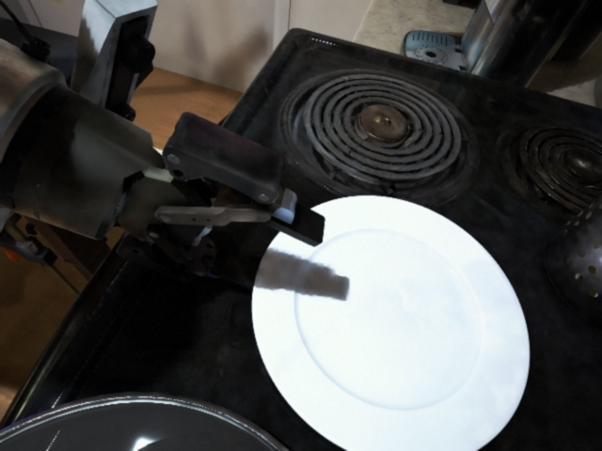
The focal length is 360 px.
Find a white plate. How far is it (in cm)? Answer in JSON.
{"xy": [427, 334], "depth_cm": 29.5}
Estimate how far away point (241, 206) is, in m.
0.204
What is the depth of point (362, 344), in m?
0.286
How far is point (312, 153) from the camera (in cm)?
44.4
